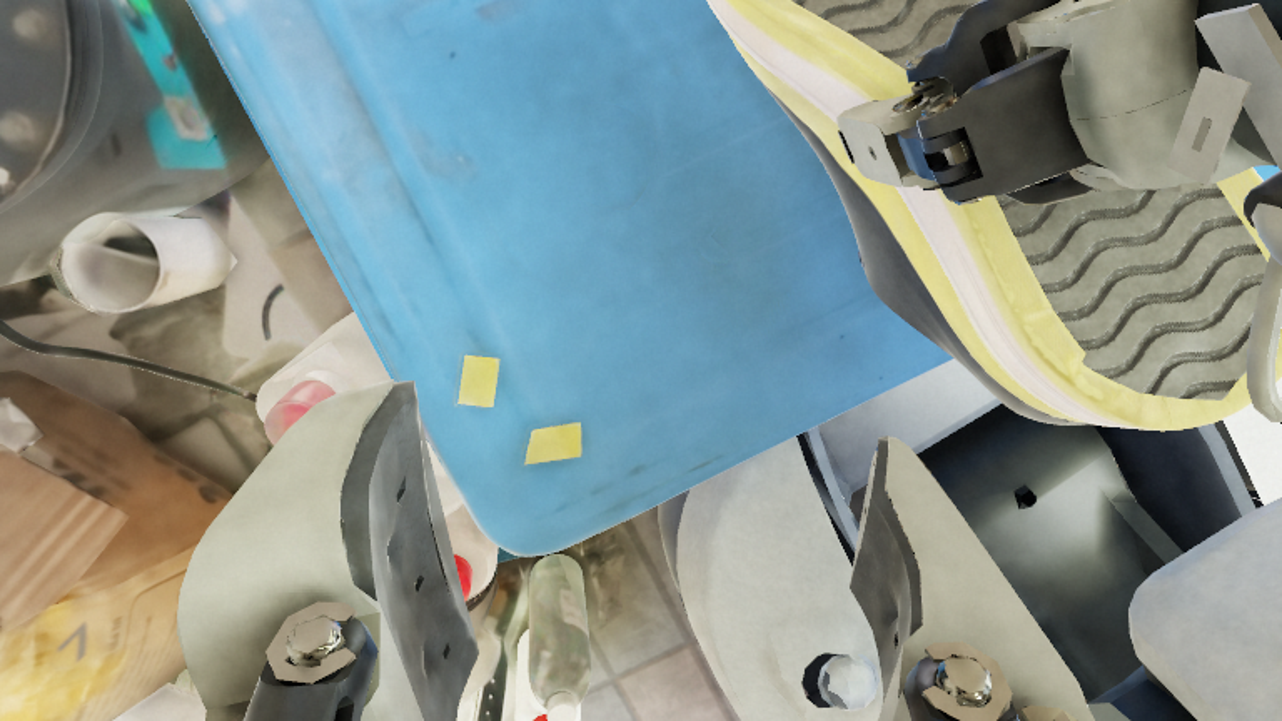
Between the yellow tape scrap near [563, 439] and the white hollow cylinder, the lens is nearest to the yellow tape scrap.
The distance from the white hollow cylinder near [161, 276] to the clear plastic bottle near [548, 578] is 50.9 cm.
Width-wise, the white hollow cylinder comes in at 8.1 cm.
